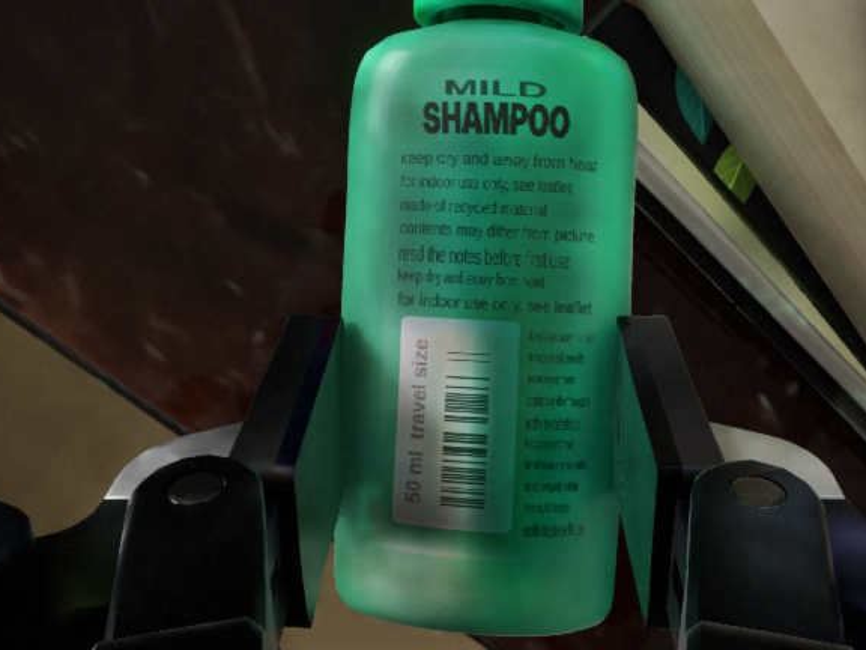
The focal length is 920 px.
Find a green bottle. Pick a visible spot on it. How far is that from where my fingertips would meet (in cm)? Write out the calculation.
Where the fingertips would meet: pixel (479, 374), depth ≈ 13.1 cm
Green bottle: pixel (520, 277), depth ≈ 11.9 cm
Ahead = object depth − fingertip depth = 11.9 − 13.1 = -1.2 cm
Right of the fingertips ≈ 0.5 cm
Down from the fingertips ≈ -1.3 cm
Total distance = √(ahead² + right² + down²) = √((-1.2)² + 0.5² + (-1.3)²) = 1.8 cm
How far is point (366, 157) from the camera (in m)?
0.12
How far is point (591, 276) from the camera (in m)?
0.12
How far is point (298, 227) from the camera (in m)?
0.20
